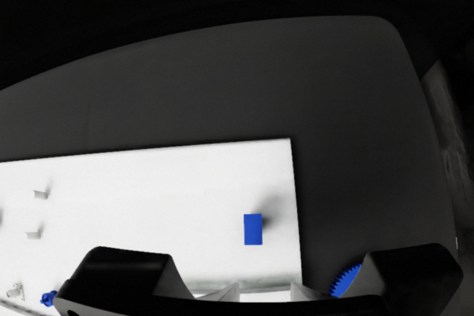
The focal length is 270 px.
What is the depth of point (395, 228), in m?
0.197
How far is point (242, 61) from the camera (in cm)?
23.5
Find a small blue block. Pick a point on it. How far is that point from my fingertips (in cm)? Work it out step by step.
Where the fingertips would meet: pixel (265, 287), depth: about 14.7 cm
Small blue block: pixel (249, 223), depth: about 17.0 cm
Forward = object depth - fingertip depth = 17.0 - 14.7 = 2.3 cm
Right of the fingertips: about -1.0 cm
Down from the fingertips: about -3.4 cm
Total distance = sqrt(forward^2 + right^2 + down^2) = sqrt(2.3^2 + (-1.0)^2 + (-3.4)^2) = 4.2 cm
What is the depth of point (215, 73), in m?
0.232
